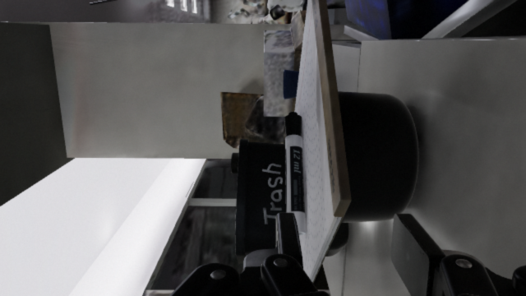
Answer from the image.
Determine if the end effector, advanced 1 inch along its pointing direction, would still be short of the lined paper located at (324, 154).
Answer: Yes
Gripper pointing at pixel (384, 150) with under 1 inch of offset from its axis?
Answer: No
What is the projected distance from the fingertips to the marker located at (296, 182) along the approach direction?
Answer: 7 inches
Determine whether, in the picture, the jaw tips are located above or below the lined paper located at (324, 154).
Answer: Below
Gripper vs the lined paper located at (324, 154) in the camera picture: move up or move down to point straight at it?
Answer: Up
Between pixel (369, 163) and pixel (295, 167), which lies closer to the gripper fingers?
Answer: Pixel (369, 163)
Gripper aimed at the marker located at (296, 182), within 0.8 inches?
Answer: No
